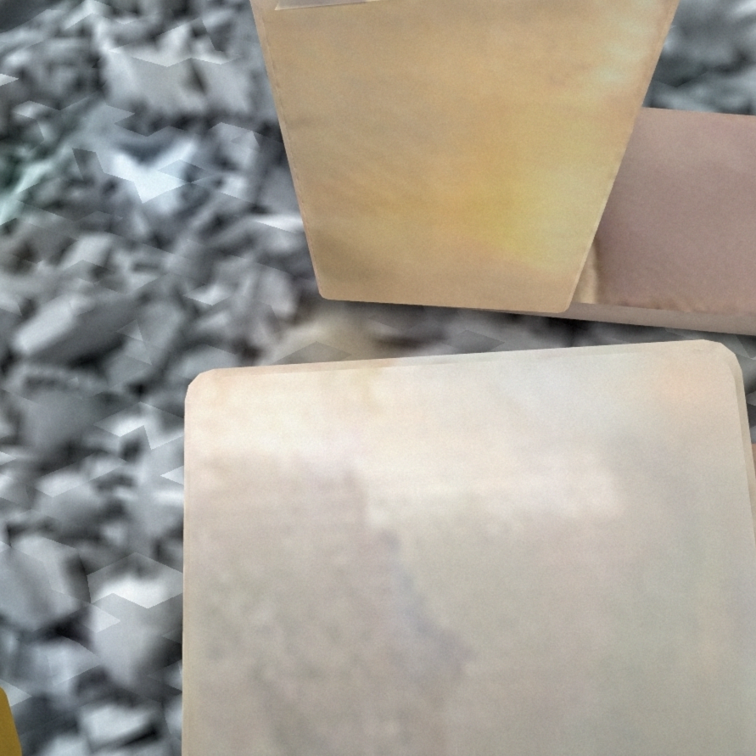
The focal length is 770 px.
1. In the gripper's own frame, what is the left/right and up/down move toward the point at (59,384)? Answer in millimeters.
left: 90 and down: 15
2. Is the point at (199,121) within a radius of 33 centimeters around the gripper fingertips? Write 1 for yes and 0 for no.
1
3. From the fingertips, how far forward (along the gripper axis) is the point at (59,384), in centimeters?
11.8
